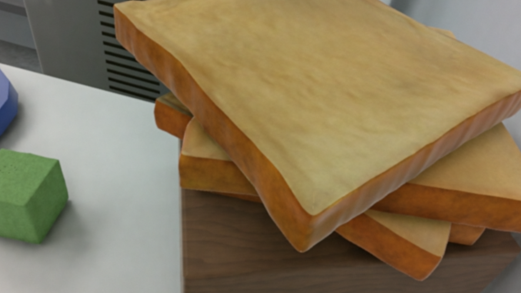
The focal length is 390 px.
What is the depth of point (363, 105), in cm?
12.1
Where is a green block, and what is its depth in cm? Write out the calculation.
Location: (0, 197)
Opposite edges: (6, 237), (23, 152)
Size in the image = √((23 − 6)² + (237 − 152)²) = 87 px
Actual size ≈ 4.7 cm
Depth = focal length × actual size / size in the image = 390 × 4.7 / 87 = 21.1 cm
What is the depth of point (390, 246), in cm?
12.3
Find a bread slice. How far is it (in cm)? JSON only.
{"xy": [313, 155], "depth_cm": 10.2}
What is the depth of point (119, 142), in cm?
28.5
